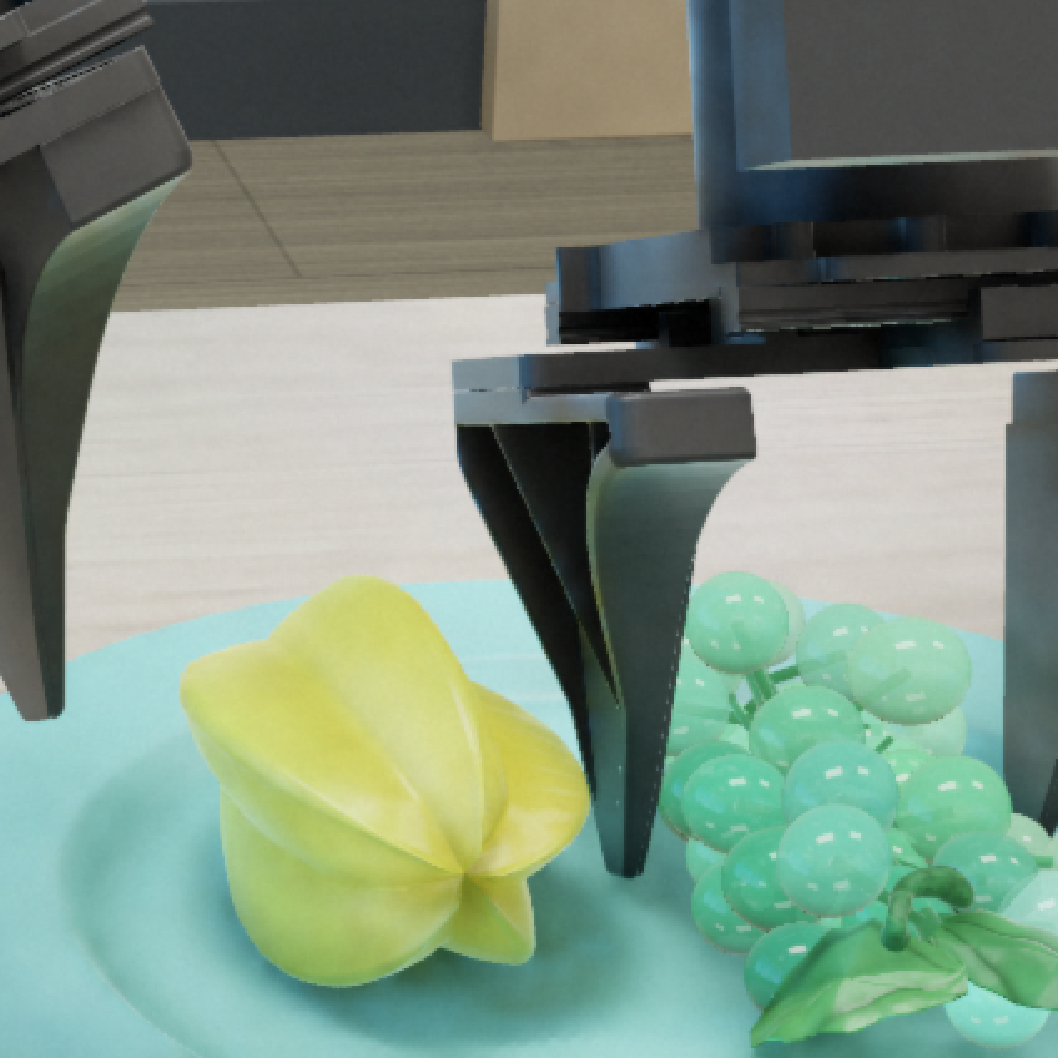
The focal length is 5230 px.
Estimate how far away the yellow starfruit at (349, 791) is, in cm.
84.2
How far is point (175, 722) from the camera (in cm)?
89.2
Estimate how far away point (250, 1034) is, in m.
0.80
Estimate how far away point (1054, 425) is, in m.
0.84
